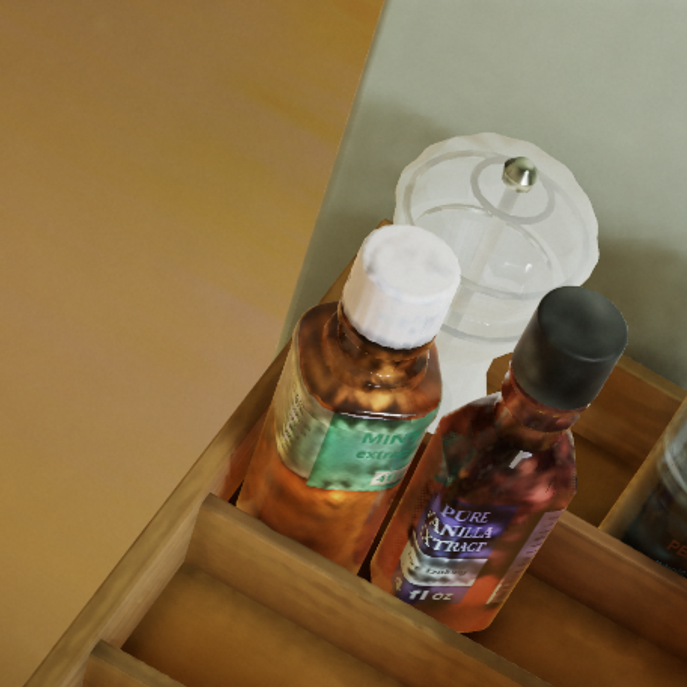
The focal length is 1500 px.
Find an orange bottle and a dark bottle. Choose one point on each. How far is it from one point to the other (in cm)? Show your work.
Orange bottle: at (327, 500), depth ≈ 43.6 cm
Dark bottle: at (503, 457), depth ≈ 41.3 cm
Offset in the image plane ≈ 5.4 cm
Depth offset = 43.6 − 41.3 = 2.3 cm
Total distance = √(offset in the image plane² + depth offset²) = √(5.4² + 2.3²) = 5.9 cm
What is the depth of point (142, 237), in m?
1.743
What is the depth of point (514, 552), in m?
0.451
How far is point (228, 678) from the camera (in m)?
0.456
